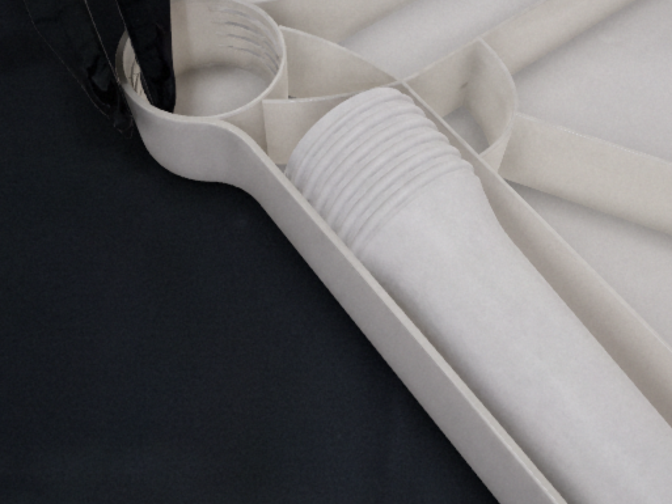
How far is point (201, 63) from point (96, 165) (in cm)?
5.9

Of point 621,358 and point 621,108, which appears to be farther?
point 621,108

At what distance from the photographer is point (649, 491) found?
193 mm

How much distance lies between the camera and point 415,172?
22.6 centimetres

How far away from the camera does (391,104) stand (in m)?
0.240

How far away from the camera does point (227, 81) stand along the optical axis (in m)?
0.305

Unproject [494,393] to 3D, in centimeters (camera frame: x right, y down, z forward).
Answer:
(4.4, 4.0, 21.3)

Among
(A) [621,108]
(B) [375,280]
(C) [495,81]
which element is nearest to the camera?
(B) [375,280]

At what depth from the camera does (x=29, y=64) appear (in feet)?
1.038

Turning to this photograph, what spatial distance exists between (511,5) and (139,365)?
21.5cm

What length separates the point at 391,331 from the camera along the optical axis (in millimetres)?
232

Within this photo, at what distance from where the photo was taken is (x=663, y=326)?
10.20 inches

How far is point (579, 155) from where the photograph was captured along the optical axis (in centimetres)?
26.0

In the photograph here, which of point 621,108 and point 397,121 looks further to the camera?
point 621,108

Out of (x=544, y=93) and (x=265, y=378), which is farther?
(x=544, y=93)

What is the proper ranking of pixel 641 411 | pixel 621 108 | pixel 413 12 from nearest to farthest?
pixel 641 411 < pixel 621 108 < pixel 413 12

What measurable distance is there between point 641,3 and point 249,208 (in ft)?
0.637

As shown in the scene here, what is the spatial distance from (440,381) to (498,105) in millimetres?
111

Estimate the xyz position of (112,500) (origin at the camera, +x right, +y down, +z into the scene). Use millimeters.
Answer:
(-69, 77, 236)

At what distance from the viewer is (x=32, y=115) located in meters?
0.304

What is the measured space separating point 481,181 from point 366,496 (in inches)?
4.25

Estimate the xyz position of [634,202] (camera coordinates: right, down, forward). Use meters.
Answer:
(0.106, -0.018, 0.269)

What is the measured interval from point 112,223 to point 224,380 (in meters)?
0.075
